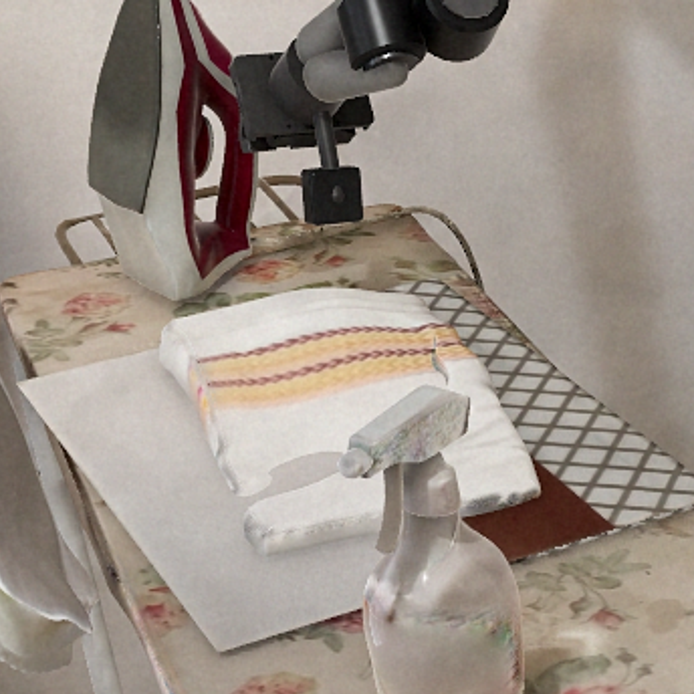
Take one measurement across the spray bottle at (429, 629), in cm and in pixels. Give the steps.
Actual size ~ 8.6 cm
Edges: (365, 629), (522, 629)
Size in pixels = 522 - 365 = 157 px
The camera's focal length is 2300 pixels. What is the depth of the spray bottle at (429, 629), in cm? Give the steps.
Distance from the camera = focal length * actual size / size in pixels = 2300 * 8.6 / 157 = 126.0 cm
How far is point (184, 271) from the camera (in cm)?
184.2
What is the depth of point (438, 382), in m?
1.651
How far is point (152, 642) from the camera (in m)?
1.393
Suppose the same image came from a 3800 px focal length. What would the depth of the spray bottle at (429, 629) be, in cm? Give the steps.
Distance from the camera = focal length * actual size / size in pixels = 3800 * 8.6 / 157 = 208.2 cm
